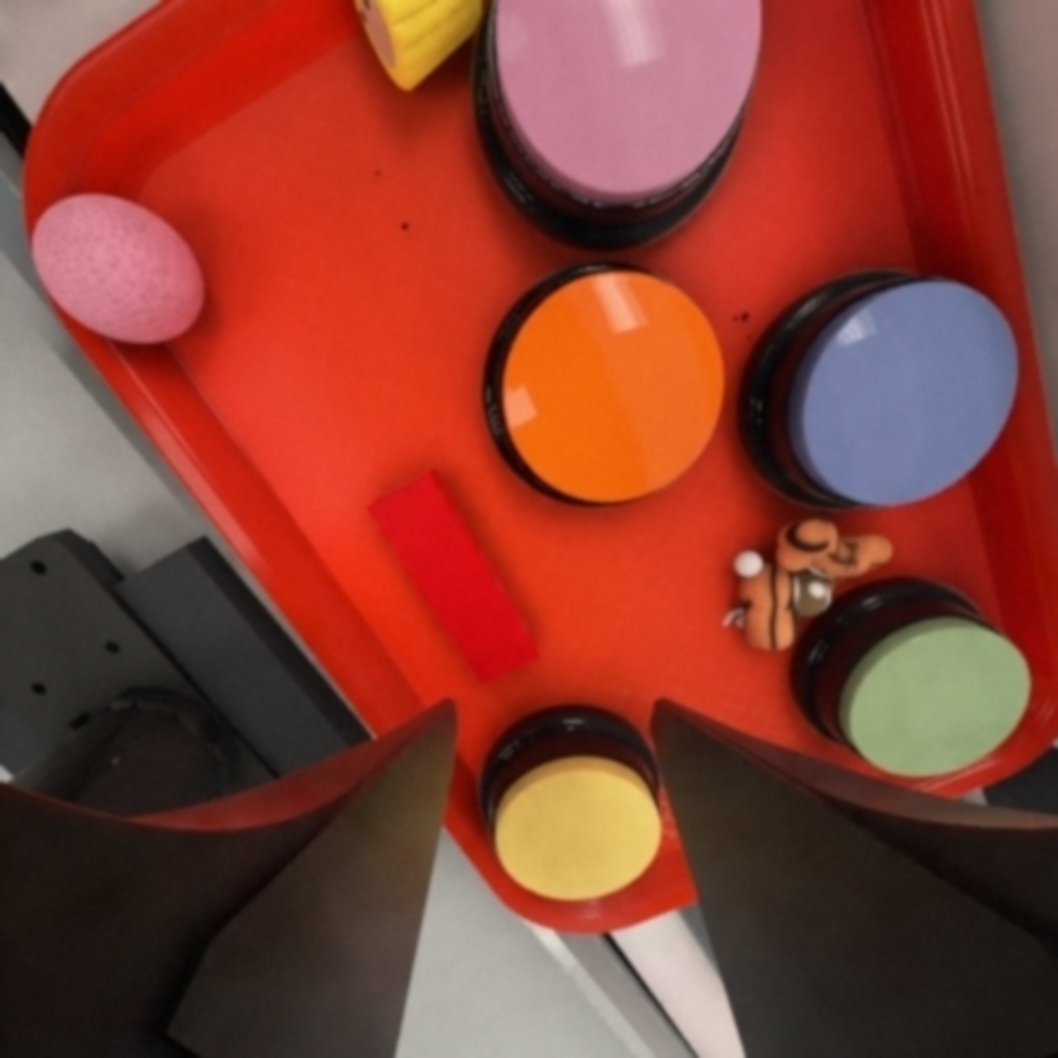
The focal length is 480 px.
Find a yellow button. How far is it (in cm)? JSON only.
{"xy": [586, 804], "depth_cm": 19.4}
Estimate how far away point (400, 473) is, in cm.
19.1
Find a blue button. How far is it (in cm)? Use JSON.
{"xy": [938, 361], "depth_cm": 14.8}
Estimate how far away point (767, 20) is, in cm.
15.3
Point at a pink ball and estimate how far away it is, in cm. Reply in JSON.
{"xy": [144, 263], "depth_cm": 13.8}
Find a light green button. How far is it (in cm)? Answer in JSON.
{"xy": [928, 681], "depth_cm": 18.4}
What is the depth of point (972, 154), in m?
0.15
